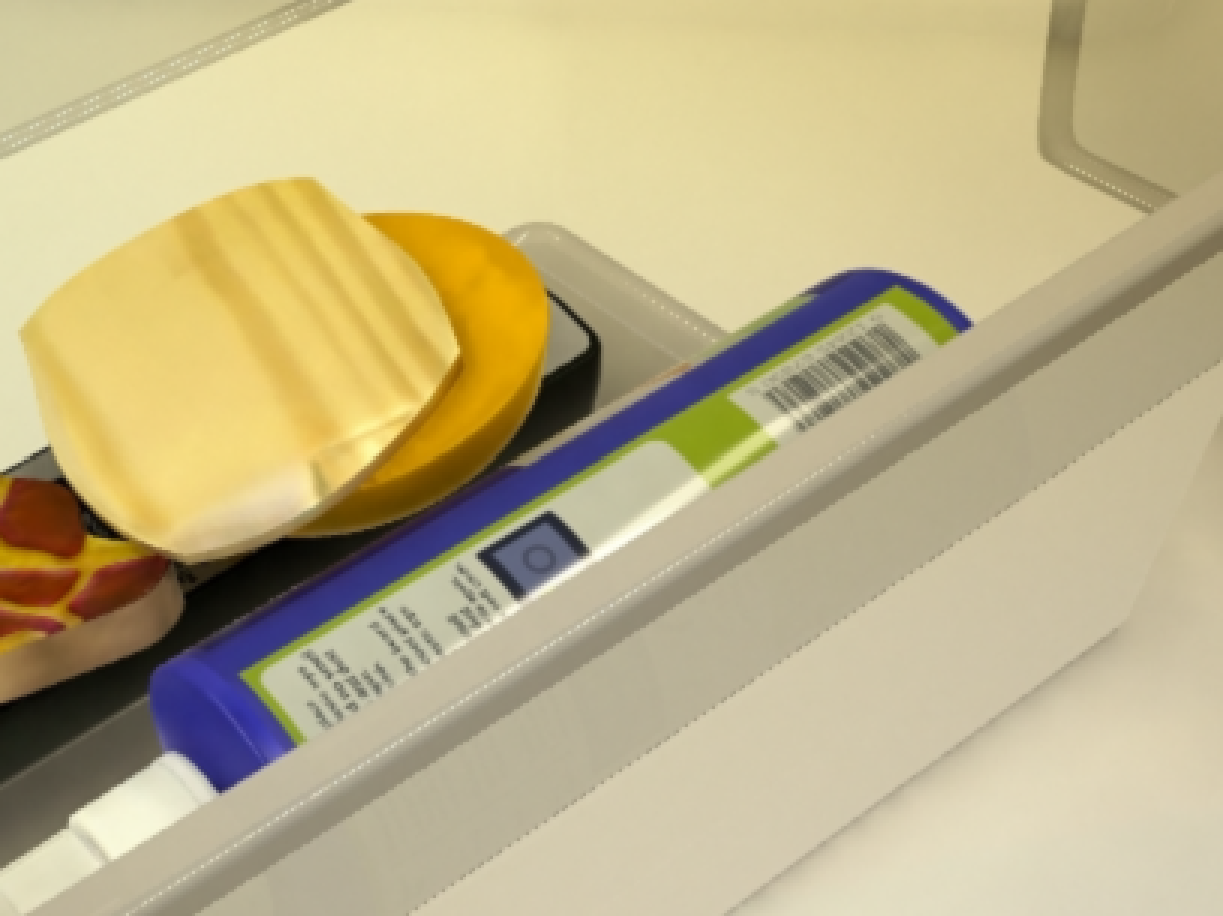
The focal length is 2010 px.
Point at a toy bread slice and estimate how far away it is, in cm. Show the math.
Location: (268, 409)
Endpoints: (63, 474), (414, 264)
Apparent size = sqrt((414 - 63)**2 + (474 - 264)**2) = 409 px
True size ~ 6.7 cm
Distance = focal length * true size / apparent size = 2010 * 6.7 / 409 = 32.9 cm
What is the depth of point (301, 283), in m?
0.336
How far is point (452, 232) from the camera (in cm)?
34.6
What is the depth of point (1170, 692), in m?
0.325
